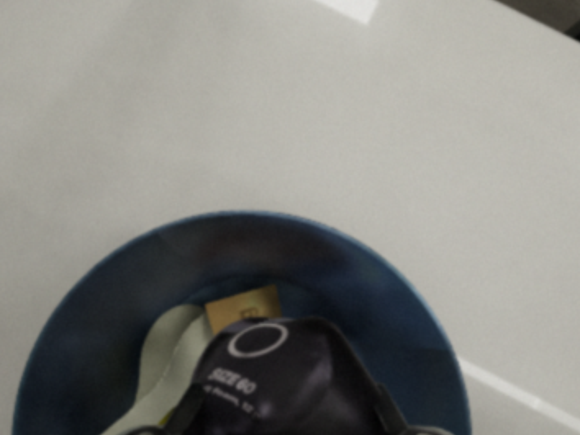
Ranking the spot at pixel (89,334) and the spot at pixel (143,339) by distance from the camera, which comes out farther?
=> the spot at pixel (143,339)
What's the depth to the spot at pixel (117,264), in inches?
=> ~7.0 in
Which one's nearer, the spot at pixel (148,404) or the spot at pixel (207,376)?
=> the spot at pixel (207,376)
The spot at pixel (310,350) and the spot at pixel (552,15): which of them is farther from the lens?
=> the spot at pixel (552,15)
What is the distance between the spot at pixel (89,334) and the spot at pixel (310,350), measured point to point, in inches?
=> ~4.4 in
